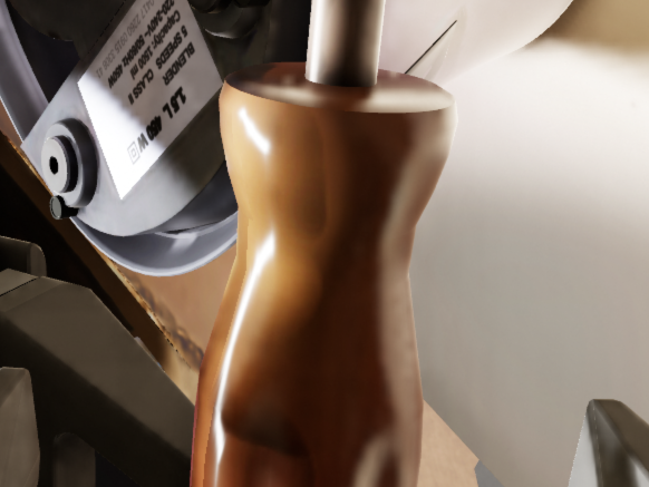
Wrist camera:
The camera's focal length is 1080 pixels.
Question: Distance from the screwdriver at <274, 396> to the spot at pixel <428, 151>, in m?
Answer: 0.030

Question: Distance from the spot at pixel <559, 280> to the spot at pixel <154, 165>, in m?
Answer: 0.167

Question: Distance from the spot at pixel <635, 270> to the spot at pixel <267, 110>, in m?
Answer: 0.266

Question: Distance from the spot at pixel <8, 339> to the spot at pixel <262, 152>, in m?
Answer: 0.072

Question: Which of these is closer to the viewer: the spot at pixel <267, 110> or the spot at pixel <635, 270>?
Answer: spot at pixel <267, 110>

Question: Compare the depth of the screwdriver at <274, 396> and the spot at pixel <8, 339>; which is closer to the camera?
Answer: screwdriver at <274, 396>

